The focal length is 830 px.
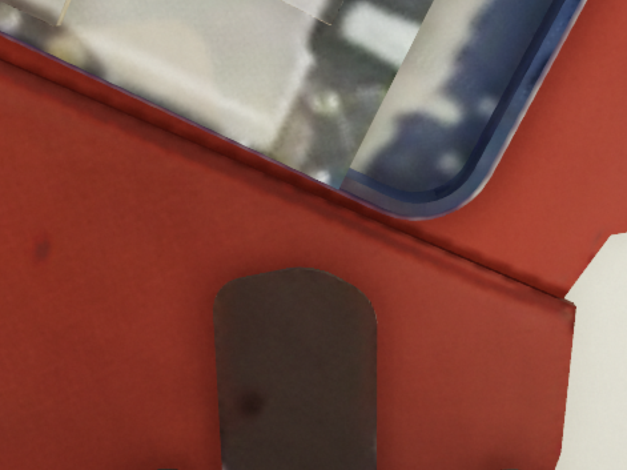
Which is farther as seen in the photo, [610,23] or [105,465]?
[105,465]

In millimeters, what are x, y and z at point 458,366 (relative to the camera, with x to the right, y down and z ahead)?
(18, 17, 105)

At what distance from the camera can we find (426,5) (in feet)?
0.265

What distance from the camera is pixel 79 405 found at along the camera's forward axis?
0.109m

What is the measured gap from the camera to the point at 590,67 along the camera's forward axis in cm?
9.3

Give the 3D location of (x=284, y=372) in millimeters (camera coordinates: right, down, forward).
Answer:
(-4, 17, 103)

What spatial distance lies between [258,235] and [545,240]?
1.36 inches

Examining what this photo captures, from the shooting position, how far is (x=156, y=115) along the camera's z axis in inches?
3.80

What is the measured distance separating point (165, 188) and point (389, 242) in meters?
0.027

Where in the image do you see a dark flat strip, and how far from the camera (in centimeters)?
[297, 376], 10.3 centimeters

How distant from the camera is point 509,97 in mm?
86

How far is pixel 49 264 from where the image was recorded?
0.337ft

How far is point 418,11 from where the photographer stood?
0.081 meters

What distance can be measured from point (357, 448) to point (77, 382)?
0.036 metres

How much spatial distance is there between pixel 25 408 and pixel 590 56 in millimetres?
82

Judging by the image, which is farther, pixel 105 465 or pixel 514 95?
pixel 105 465

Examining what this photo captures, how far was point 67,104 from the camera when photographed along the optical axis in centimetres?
9.7
